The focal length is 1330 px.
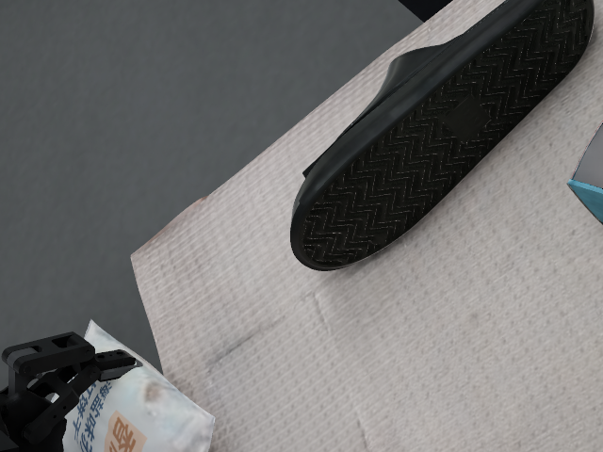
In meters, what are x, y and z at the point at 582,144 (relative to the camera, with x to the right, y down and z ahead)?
(0.194, -0.056, 0.915)

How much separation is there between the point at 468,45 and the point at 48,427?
0.385 m

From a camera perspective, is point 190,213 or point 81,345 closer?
point 81,345

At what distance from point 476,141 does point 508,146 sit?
0.025 m

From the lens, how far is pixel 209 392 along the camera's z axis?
1044mm

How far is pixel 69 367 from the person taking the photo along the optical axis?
3.082 feet

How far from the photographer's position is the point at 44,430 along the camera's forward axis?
35.79 inches

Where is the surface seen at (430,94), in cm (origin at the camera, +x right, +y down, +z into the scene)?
(8.6, -8.8, 88.6)

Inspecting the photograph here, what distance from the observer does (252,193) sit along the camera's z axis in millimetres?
1093

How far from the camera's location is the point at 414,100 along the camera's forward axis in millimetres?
887

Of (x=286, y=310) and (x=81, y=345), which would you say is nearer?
(x=81, y=345)

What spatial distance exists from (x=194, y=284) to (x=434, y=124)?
11.16 inches

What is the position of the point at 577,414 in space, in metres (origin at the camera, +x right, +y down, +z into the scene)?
(0.175, 0.120, 0.846)

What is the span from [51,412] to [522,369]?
32.1 centimetres

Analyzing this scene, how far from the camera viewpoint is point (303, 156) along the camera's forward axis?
1072 millimetres

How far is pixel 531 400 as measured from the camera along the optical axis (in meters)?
0.869

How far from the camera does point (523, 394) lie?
2.871 feet

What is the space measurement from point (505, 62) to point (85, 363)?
0.357 m

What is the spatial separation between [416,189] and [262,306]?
0.564 feet

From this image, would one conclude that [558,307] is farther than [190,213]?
No

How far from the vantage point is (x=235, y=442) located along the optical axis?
101.0cm

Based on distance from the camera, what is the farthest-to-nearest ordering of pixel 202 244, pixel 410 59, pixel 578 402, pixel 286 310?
pixel 202 244
pixel 286 310
pixel 410 59
pixel 578 402

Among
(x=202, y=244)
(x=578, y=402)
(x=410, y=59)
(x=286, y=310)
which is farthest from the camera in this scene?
(x=202, y=244)
